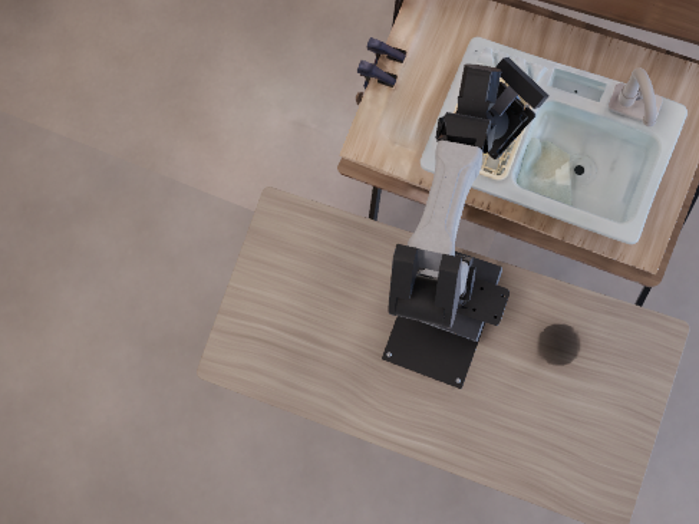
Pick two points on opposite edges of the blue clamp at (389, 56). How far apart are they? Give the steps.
True span ≈ 7.4 cm
Edges: (367, 48), (403, 62)
Span in the image = √((403 - 367)² + (62 - 48)²) = 39 px
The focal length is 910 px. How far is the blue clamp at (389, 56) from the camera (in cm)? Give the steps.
Depth = focal length · true span / span in the image = 910 · 7.4 / 39 = 172.7 cm
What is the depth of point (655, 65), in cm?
167.9
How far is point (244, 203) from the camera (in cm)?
249.9
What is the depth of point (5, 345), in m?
2.54
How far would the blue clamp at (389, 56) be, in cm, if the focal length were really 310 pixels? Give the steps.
Depth = focal length · true span / span in the image = 310 · 7.4 / 39 = 58.8 cm
